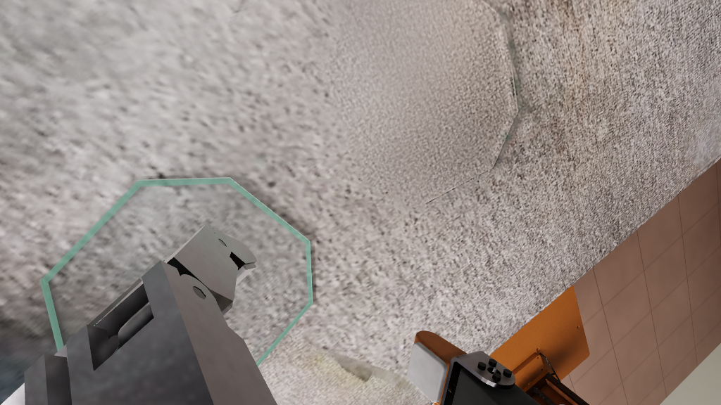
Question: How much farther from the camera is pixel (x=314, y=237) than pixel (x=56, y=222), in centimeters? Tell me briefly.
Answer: Depth difference is 6.1 cm.

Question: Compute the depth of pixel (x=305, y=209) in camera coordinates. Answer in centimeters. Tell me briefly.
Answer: 25.3 cm.

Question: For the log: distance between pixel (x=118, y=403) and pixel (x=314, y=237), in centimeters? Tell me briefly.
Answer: Straight line: 18.5 cm.

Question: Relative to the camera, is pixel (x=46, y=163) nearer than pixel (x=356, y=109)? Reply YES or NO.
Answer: YES

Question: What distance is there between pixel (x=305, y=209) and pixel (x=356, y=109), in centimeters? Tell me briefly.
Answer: I'd say 7.8 cm.

